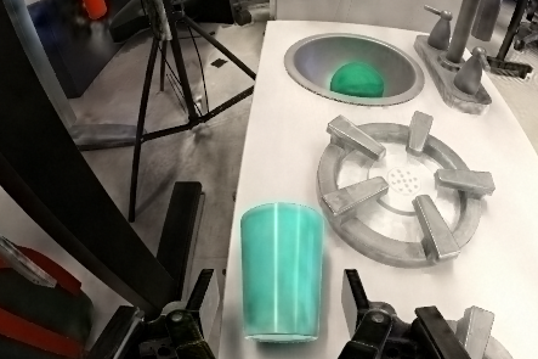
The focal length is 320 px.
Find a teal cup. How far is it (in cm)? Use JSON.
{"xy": [279, 299], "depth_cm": 14.8}
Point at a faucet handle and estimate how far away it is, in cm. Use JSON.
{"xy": [466, 79], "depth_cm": 28.6}
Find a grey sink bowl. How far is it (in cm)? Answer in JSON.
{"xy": [400, 73], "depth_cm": 37.1}
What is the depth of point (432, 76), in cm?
33.1
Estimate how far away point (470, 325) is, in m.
0.151
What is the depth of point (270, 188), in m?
0.238
